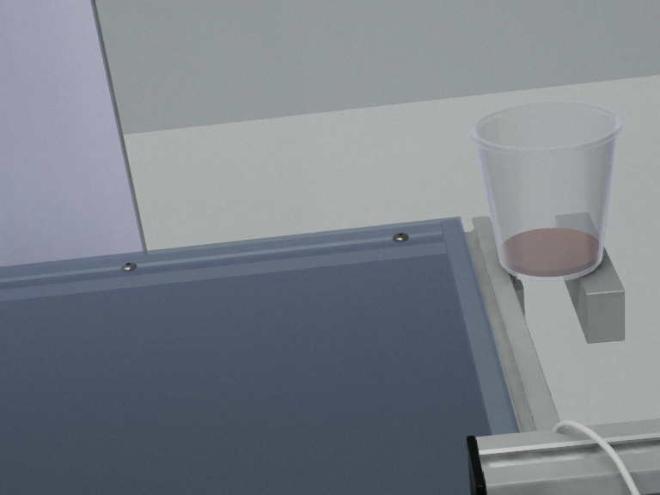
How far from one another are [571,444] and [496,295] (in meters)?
0.19

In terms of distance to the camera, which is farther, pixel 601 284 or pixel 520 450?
pixel 601 284

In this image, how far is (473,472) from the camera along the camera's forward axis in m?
0.37

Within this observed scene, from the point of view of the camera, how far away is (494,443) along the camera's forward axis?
38.7 cm

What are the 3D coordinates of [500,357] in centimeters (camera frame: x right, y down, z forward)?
(8.2, 5.3, 52.2)

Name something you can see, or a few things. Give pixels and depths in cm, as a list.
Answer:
- cup (564,143): 59.3 cm

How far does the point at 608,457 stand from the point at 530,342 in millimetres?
145

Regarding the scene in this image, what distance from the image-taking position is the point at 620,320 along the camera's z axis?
557mm

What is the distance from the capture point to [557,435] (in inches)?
15.24

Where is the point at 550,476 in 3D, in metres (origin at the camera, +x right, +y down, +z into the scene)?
(0.074, 0.077, 0.366)

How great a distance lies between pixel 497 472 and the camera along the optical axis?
0.37 metres

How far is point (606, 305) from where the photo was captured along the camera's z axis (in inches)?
21.79

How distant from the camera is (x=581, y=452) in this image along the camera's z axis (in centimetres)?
38.6

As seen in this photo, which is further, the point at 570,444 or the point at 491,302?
the point at 491,302

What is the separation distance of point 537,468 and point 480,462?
0.94 inches

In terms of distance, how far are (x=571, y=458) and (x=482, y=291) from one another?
0.21 meters

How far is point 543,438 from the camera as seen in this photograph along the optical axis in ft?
1.27
